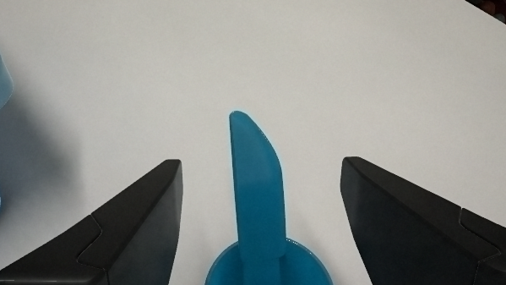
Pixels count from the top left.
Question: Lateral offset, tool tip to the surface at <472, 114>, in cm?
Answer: From here, 15.2 centimetres to the right.

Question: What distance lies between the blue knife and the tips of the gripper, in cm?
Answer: It measures 2.8 centimetres.

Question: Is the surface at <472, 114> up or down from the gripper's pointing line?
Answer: Move the gripper down.

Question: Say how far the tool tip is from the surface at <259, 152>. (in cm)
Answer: It's 2.1 centimetres.

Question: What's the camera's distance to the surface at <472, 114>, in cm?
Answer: The surface at <472, 114> sits about 26.4 centimetres away.

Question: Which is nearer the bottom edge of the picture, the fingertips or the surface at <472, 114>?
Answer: The fingertips are nearer the bottom of the picture than the surface at <472, 114>.

